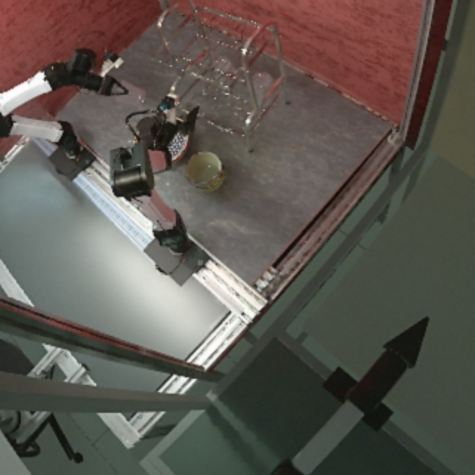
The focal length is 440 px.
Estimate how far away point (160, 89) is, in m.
1.629
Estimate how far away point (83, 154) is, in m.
1.585
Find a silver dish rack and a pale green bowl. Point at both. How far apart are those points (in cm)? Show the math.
Silver dish rack: pixel (259, 30), depth ≈ 108.3 cm
Pale green bowl: pixel (203, 167), depth ≈ 138.4 cm
Offset across the image ≈ 36.7 cm
Depth offset = 138.4 - 108.3 = 30.1 cm
Distance = √(offset across the image² + depth offset²) = √(36.7² + 30.1²) = 47.5 cm
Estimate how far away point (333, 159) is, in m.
1.349
